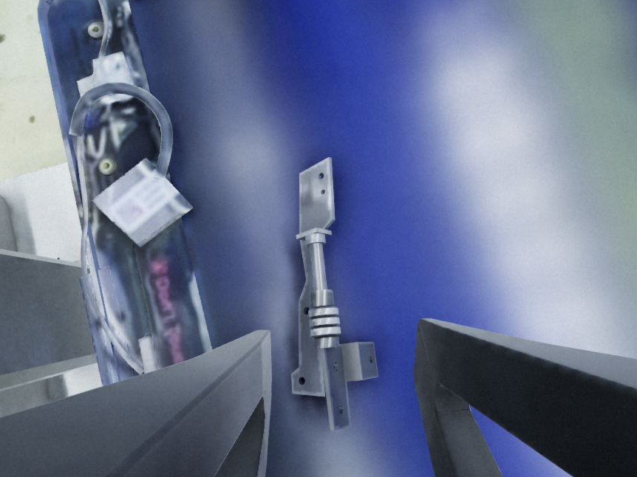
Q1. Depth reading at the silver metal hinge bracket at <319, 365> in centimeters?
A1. 12.8 cm.

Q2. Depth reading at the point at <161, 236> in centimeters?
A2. 14.2 cm.

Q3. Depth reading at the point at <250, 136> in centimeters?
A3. 14.7 cm.

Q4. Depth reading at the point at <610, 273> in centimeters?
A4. 14.2 cm.

